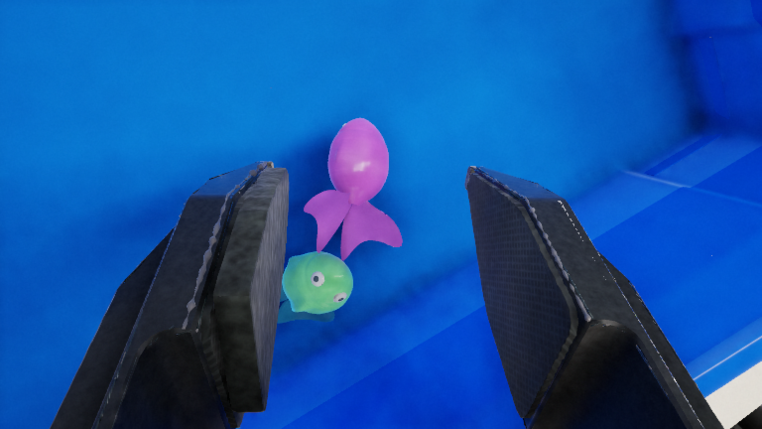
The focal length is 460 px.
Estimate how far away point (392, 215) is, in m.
0.157
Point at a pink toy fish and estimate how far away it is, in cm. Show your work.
Pixel: (354, 139)
Edges: (338, 132), (356, 246)
Size in the image = sqrt((356 - 338)^2 + (246 - 132)^2) = 115 px
True size ≈ 3.0 cm
Depth = focal length * true size / size in the image = 460 * 3.0 / 115 = 12.0 cm
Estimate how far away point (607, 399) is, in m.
0.061
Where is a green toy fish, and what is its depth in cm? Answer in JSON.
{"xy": [328, 286], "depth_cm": 10.9}
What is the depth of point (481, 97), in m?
0.153
